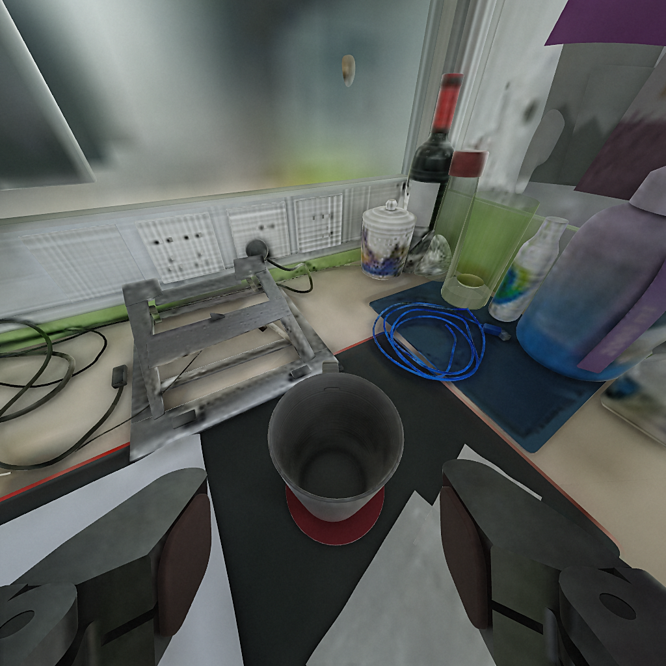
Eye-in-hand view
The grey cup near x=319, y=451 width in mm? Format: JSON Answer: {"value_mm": 84}
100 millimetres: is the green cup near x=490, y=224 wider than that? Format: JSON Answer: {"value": false}
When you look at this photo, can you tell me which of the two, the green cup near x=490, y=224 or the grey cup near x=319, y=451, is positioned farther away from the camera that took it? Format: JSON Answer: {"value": "green cup"}
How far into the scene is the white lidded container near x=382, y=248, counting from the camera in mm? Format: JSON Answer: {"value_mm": 446}
